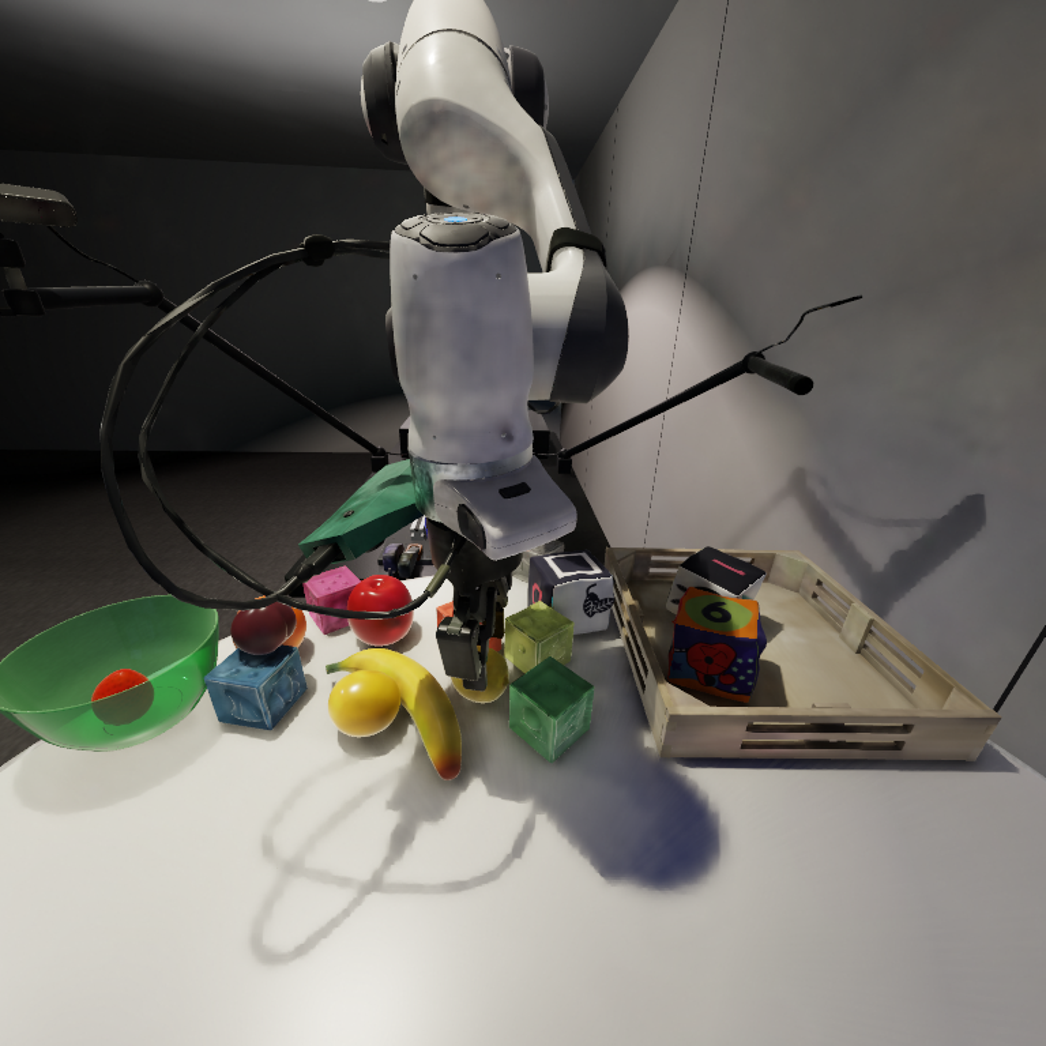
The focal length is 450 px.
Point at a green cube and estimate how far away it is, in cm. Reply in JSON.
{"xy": [549, 714], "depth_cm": 36.4}
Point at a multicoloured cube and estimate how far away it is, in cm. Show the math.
Position in the image: (726, 639)
Edge pixels: (706, 692), (728, 598)
Size in pixels = sqrt((728 - 706)**2 + (692 - 598)**2) = 97 px
Actual size ~ 9.9 cm
Depth = focal length * actual size / size in pixels = 450 * 9.9 / 97 = 45.9 cm
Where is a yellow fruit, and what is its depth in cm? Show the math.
Position in the image: (365, 695)
Edge pixels: (328, 703), (400, 703)
Size in pixels = 400 - 328 = 72 px
Actual size ~ 5.9 cm
Depth = focal length * actual size / size in pixels = 450 * 5.9 / 72 = 36.9 cm
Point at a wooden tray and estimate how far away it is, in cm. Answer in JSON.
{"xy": [821, 680], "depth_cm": 47.6}
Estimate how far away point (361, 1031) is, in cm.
23.7
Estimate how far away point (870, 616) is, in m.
0.501
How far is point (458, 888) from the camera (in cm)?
29.7
